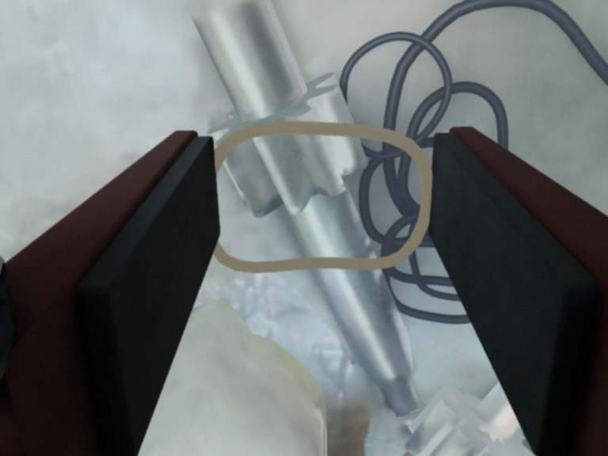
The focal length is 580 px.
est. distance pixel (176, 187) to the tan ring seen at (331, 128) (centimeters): 3.6
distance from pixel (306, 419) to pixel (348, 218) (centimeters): 6.7
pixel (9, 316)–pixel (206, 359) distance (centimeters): 13.1
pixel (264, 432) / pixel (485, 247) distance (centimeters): 11.3
